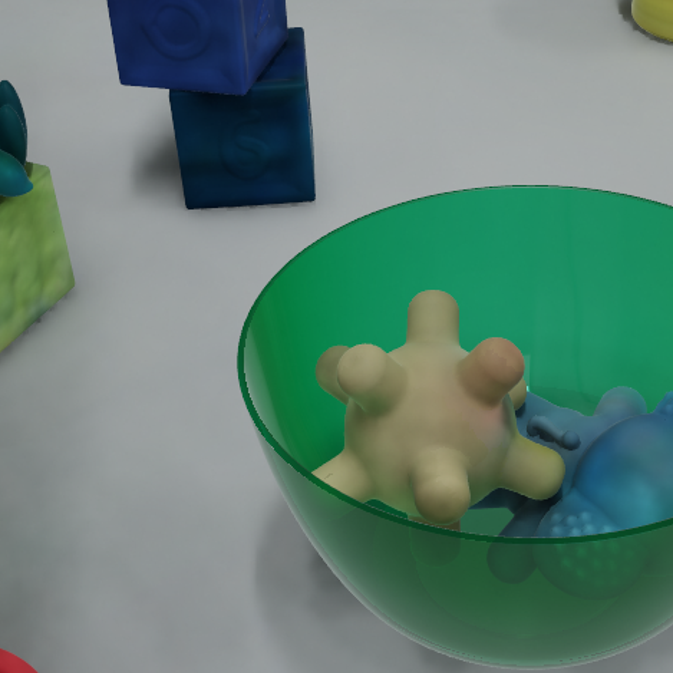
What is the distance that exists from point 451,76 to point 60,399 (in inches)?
10.85

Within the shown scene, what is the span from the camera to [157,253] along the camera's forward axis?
0.56 m

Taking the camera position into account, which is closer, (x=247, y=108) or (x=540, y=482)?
(x=540, y=482)

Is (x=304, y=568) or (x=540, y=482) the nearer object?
(x=540, y=482)

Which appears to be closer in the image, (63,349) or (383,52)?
(63,349)

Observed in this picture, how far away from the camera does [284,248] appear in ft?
1.82

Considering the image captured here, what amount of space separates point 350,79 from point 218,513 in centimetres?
29.7

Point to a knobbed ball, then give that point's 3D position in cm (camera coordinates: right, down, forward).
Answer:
[419, 419], at (2.2, 2.2, 36.5)

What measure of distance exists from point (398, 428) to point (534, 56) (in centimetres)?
35.8

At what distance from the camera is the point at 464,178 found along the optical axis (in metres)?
0.59

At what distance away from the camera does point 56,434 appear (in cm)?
47.2

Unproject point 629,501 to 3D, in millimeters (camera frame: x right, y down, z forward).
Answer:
(77, 43, 366)

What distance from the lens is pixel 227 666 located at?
0.39m

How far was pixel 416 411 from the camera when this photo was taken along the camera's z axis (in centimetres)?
36.6

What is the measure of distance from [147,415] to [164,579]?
78 mm

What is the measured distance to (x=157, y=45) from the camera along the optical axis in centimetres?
54.1

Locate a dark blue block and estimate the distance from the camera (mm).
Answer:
(224, 155), 567 mm

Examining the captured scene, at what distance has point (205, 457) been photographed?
45.8 centimetres

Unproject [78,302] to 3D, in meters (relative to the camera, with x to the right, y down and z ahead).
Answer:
(-0.099, -0.013, 0.534)
